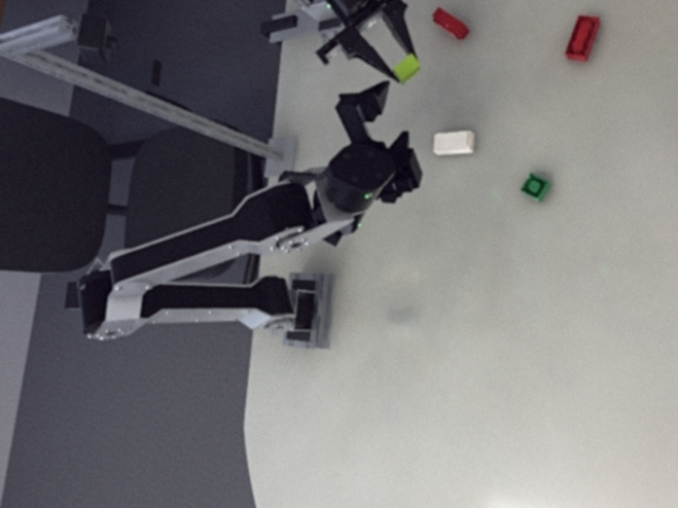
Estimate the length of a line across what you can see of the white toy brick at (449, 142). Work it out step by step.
Physical size: about 6.6 cm
Endpoints: (434, 144), (474, 141)
Apparent size = sqrt((474 - 434)^2 + (144 - 141)^2) = 40 px
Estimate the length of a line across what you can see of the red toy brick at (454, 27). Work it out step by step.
Physical size: about 7.0 cm
Endpoints: (433, 13), (467, 35)
Apparent size = sqrt((467 - 433)^2 + (35 - 13)^2) = 40 px
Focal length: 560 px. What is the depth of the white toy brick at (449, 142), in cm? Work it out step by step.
Depth = focal length * physical size / apparent size = 560 * 6.6 / 40 = 92.4 cm
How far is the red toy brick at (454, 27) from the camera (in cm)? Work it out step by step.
Depth = focal length * physical size / apparent size = 560 * 7.0 / 40 = 98.0 cm
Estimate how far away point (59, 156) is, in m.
1.584
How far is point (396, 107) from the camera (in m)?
1.009
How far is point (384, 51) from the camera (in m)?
1.047
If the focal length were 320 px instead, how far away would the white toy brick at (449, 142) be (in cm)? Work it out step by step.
Depth = focal length * physical size / apparent size = 320 * 6.6 / 40 = 52.8 cm
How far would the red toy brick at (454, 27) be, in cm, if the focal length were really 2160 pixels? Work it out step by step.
Depth = focal length * physical size / apparent size = 2160 * 7.0 / 40 = 378.0 cm
